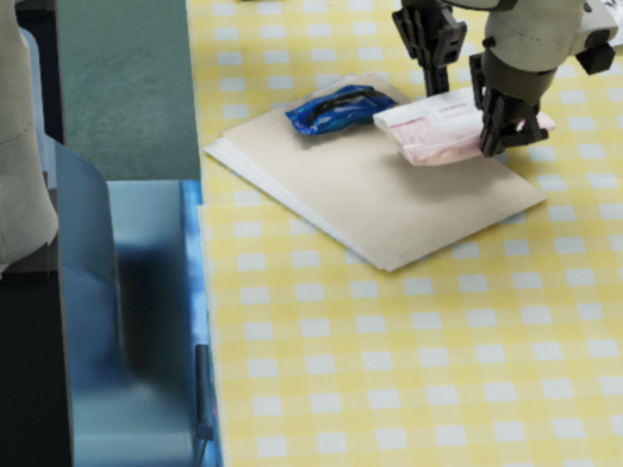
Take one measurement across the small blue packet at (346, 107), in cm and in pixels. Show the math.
Physical size ≈ 11.5 cm
Edge pixels: (290, 120), (390, 97)
Size in the image = √((390 - 290)² + (120 - 97)²) = 103 px
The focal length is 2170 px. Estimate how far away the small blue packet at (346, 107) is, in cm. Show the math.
Distance from the camera = focal length × physical size / size in the image = 2170 × 11.5 / 103 = 242.3 cm
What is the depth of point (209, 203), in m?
2.284
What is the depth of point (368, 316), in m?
2.132
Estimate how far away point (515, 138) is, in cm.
219.6
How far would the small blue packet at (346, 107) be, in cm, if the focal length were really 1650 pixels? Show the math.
Distance from the camera = focal length × physical size / size in the image = 1650 × 11.5 / 103 = 184.2 cm
